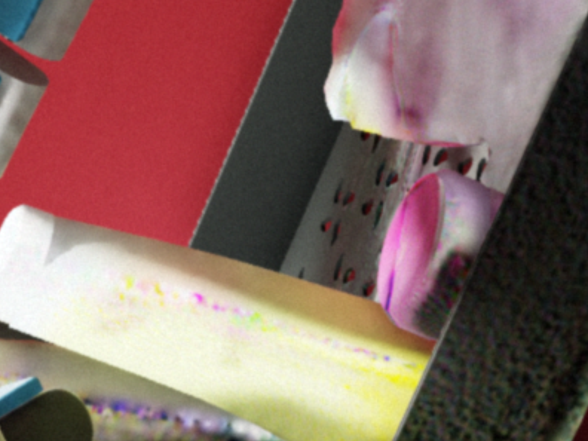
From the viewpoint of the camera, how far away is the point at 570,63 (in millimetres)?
329

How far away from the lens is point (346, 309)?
0.362m

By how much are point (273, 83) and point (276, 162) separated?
0.080 feet

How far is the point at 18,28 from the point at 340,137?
0.610 feet

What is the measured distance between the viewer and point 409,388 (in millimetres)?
353

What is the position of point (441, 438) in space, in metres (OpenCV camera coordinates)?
(0.029, 0.042, 0.348)

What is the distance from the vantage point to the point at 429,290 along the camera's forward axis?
34.3cm

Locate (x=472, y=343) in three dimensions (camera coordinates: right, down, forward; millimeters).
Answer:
(34, 24, 343)

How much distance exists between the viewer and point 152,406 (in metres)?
0.380

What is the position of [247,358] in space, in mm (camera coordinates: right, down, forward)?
(-9, 27, 352)

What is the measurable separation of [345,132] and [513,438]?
7.69 inches

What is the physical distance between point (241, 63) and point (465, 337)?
220 mm

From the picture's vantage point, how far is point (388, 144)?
0.492 m

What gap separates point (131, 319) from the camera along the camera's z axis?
34.9 cm

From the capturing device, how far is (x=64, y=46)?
1.207 feet

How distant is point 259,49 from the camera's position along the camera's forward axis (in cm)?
54.4
